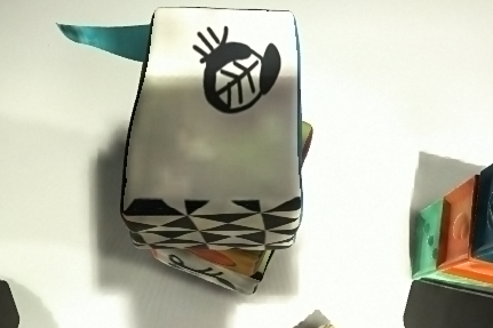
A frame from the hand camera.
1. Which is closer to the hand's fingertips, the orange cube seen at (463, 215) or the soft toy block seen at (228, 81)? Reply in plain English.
Closer one's the soft toy block.
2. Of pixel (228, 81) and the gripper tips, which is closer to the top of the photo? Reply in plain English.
Pixel (228, 81) is closer to the top edge than the gripper tips.
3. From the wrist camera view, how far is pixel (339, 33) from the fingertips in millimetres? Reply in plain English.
406 millimeters away.
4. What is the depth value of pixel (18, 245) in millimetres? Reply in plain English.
That's 407 millimeters.
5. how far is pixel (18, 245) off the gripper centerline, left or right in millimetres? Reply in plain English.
Maybe 167 millimeters to the left.
